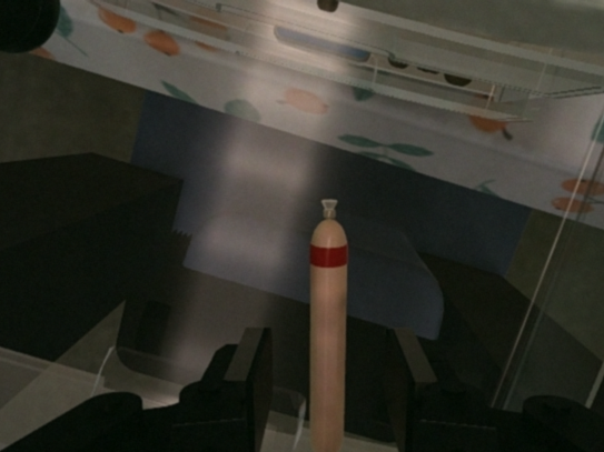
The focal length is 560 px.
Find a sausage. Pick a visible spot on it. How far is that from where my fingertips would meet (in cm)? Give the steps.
Where the fingertips would meet: pixel (328, 369), depth: about 15.3 cm
Sausage: pixel (329, 415), depth: about 17.4 cm
Forward = object depth - fingertip depth = 17.4 - 15.3 = 2.1 cm
Right of the fingertips: about 0.1 cm
Down from the fingertips: about 1.8 cm
Total distance = sqrt(forward^2 + right^2 + down^2) = sqrt(2.1^2 + 0.1^2 + 1.8^2) = 2.8 cm
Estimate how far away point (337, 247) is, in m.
0.162
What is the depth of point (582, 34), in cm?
10.1
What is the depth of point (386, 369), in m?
0.155
